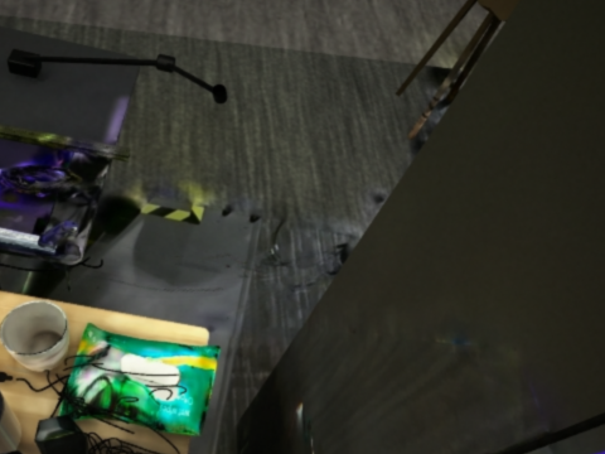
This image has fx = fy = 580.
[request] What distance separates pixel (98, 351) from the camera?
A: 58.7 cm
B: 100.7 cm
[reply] B
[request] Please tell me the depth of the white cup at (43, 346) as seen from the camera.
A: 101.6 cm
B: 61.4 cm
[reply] A
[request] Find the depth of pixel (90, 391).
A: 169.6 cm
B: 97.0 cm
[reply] B
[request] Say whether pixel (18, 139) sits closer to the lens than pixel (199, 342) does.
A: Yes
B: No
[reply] B
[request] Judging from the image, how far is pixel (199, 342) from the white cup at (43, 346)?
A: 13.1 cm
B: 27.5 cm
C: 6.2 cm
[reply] B
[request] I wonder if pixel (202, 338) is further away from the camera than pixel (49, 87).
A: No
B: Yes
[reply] A
